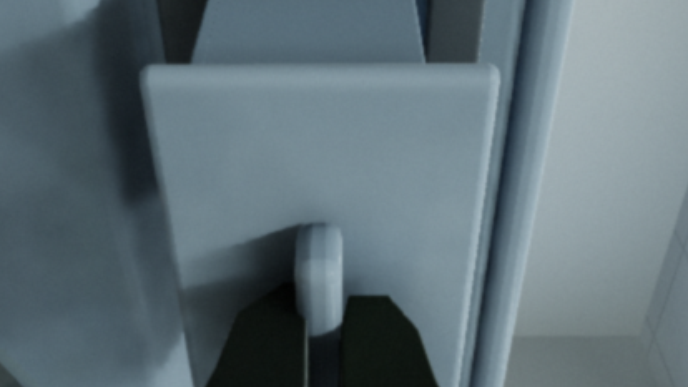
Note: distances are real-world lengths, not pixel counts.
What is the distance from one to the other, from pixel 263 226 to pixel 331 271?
15mm

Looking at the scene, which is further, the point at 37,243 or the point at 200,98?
the point at 37,243

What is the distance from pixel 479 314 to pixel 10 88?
140 millimetres

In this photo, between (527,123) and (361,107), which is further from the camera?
(527,123)

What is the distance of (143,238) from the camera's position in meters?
0.201

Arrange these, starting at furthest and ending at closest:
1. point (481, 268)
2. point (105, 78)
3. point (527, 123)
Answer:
point (481, 268) → point (527, 123) → point (105, 78)

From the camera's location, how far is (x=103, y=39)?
167mm

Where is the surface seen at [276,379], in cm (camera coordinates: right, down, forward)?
(-0.9, 2.6, 11.5)

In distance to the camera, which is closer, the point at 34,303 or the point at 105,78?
the point at 105,78

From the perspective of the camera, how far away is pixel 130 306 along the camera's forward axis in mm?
208

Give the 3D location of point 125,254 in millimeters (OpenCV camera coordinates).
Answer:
(-52, 15, 198)

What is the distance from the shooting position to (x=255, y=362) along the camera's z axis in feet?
0.386

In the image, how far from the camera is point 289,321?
0.124m

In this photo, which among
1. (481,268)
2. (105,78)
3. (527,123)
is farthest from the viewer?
(481,268)

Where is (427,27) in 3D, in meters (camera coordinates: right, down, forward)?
(0.018, -0.035, 0.176)

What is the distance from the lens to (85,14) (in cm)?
16.0

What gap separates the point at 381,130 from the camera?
0.382ft

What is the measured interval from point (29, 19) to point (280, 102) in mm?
71

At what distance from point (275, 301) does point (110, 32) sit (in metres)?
0.074

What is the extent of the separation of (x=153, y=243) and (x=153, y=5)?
0.201ft

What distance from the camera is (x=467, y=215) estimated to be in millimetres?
127

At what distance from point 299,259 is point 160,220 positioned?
0.096 metres

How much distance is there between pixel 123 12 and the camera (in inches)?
6.79
